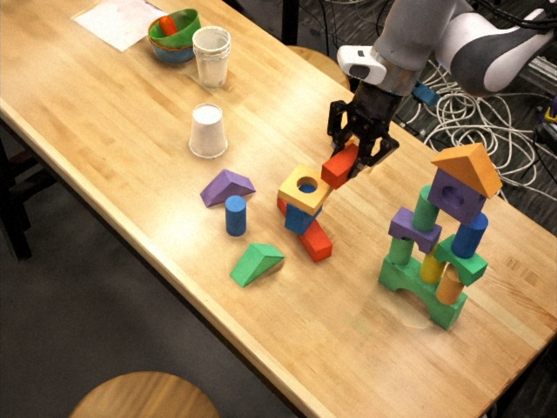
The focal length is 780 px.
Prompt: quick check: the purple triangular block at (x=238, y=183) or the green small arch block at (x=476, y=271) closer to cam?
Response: green small arch block

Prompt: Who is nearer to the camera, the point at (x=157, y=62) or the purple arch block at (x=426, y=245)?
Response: purple arch block at (x=426, y=245)

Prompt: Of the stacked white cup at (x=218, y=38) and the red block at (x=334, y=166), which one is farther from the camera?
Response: stacked white cup

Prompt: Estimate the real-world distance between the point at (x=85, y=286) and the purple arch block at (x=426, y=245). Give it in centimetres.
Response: 152

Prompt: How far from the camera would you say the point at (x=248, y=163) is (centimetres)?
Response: 157

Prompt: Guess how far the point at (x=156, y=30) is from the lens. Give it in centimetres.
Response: 175

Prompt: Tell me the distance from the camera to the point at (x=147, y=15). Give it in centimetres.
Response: 184

